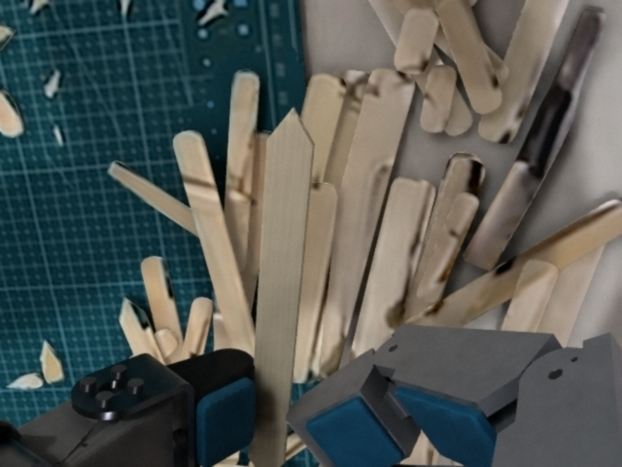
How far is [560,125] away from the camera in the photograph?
211 millimetres

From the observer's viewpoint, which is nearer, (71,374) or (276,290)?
(276,290)

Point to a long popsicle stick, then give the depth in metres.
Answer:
(278, 346), 0.165 metres

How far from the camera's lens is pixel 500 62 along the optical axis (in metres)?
0.210

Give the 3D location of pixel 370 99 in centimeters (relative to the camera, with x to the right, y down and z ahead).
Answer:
(2.2, -4.9, 21.7)

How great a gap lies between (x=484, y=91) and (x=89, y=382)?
0.522 feet

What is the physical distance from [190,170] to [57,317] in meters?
0.096

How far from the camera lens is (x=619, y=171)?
22.2cm

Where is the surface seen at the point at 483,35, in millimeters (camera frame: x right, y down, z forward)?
(61, -70, 211)

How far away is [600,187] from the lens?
0.224 meters

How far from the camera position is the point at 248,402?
16.4 cm

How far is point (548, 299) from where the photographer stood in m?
0.233

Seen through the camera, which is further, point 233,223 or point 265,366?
point 233,223

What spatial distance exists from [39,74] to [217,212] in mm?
86

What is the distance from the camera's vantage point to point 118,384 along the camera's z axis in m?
0.148

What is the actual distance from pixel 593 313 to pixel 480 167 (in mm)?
79

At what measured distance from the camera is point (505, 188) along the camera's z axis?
0.724 ft

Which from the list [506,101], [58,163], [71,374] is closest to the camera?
[506,101]
